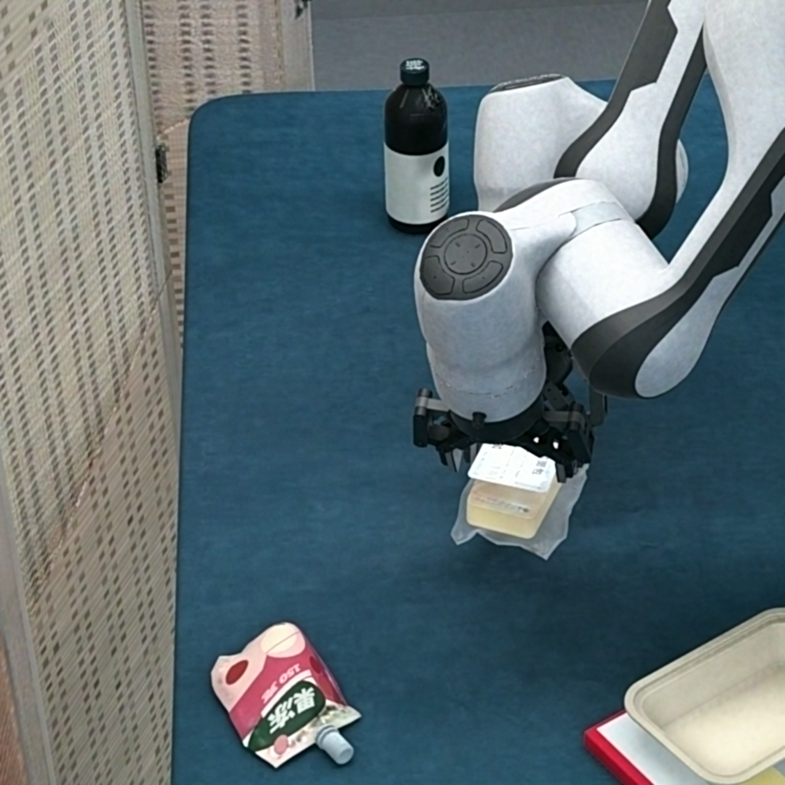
Query: What's the actual width across the pink pouch seen at (262,696) (m)? Number only.
Result: 0.09
Query: Measure how far the dark bottle seen at (406,164) and the pink pouch seen at (262,696) are from each other. Measure in m. Number only.
Result: 0.70
Query: How much distance separates the camera from the pink pouch seen at (262,696) (m)? Number only.
Result: 1.95
